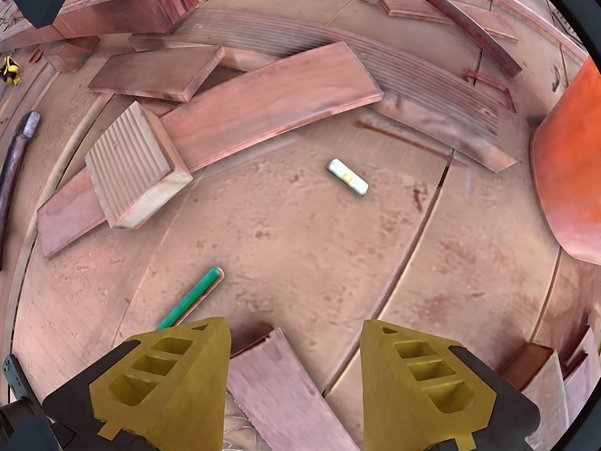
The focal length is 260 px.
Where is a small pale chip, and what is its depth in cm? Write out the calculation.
Location: (352, 183)
Edge pixels: (328, 162), (366, 190)
Size in the image = sqrt((366 - 328)^2 + (190 - 162)^2) = 47 px
True size: about 4.0 cm
Depth = focal length * true size / size in the image = 260 * 4.0 / 47 = 22.1 cm
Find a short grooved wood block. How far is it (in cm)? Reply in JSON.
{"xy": [134, 159], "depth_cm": 16.0}
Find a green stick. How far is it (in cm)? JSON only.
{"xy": [181, 309], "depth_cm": 19.8}
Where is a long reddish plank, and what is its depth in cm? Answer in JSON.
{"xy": [243, 108], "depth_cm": 19.2}
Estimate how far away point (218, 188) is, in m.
0.224
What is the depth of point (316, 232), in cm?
21.6
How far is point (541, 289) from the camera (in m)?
0.201
